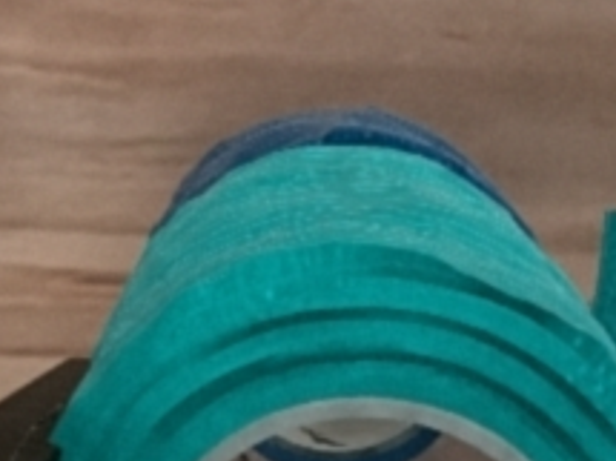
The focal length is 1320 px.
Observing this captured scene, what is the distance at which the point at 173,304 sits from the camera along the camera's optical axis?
0.084 metres

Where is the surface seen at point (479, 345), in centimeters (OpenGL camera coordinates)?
(1.1, -0.7, -8.3)

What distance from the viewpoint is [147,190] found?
196 mm

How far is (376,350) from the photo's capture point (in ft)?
0.267

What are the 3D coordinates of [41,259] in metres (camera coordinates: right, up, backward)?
(-0.040, -0.004, -0.197)

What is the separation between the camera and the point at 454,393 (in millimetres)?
82

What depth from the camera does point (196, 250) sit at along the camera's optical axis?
98 mm

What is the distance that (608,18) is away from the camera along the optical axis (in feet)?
0.636

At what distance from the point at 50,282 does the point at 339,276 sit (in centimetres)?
12.1

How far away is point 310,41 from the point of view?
0.193 metres

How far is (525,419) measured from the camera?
0.273ft

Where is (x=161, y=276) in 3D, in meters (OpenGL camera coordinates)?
(-0.011, -0.003, -0.099)

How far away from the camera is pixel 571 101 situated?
0.195 metres
